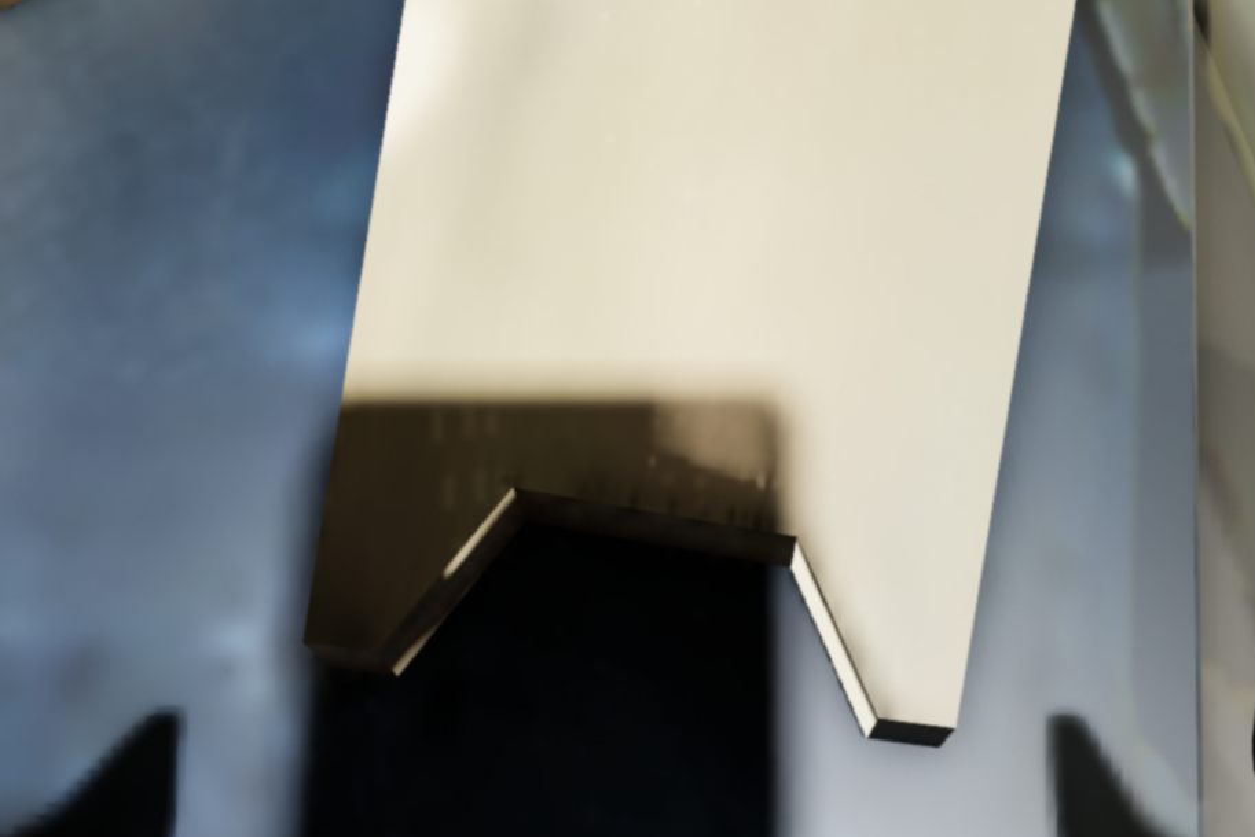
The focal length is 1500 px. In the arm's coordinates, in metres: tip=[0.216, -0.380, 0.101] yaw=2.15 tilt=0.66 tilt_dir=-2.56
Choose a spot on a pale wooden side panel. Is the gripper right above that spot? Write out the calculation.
Pale wooden side panel: at (749, 293)
Where the gripper would land: (642, 778)
Offset right in the image ≈ 0.010 m
Offset up in the image ≈ 0.045 m
Image right, in the arm's axes = (cos(yaw), sin(yaw)) = (cos(2.15), sin(2.15)) = (-0.547, 0.837)
Image up, in the arm's axes = (-sin(yaw), cos(yaw)) = (-0.837, -0.547)
Move = offset right × image right + offset up × image up = 0.010 × (-0.547, 0.837) + 0.045 × (-0.837, -0.547) = (-0.043, -0.016) m
New position = tip + move = (0.216, -0.380) + (-0.043, -0.016) = (0.173, -0.396) m
Length of the move = √((-0.043)² + (-0.016)²) = 0.046 m
Lined up (within 0.02 m)? 0.046 ≥ 0.02, so no
